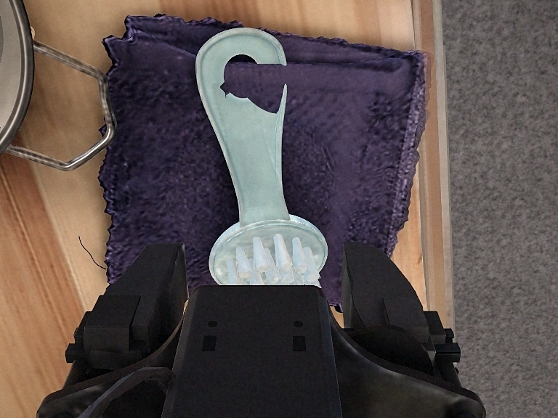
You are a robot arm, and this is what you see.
In gripper terms, how much left/right and up/down until the tool tip points at the pale teal brush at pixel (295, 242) (centimeters)?
1.1 right, 0.6 up
How far must the arm move sideways so the gripper is aligned with the silver metal pan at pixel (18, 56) (centimeters)?
7.7 left
Where does the spot at pixel (34, 182) sit laterally compared with the fingertips (centimeters)?
8.5 left
Am I closer to the spot at pixel (34, 334) or to the spot at pixel (379, 1)?
spot at pixel (379, 1)
How far must you still advance to be level with the pale teal brush (centimeters)? Number only.
0.7
If the gripper moves 1.1 centimeters in the direction it points, is it still short of the silver metal pan, or not?
Yes.
What is the projected distance from the fingertips to the spot at pixel (34, 182) along the approach direction (centimeters)? Number only.
3.4
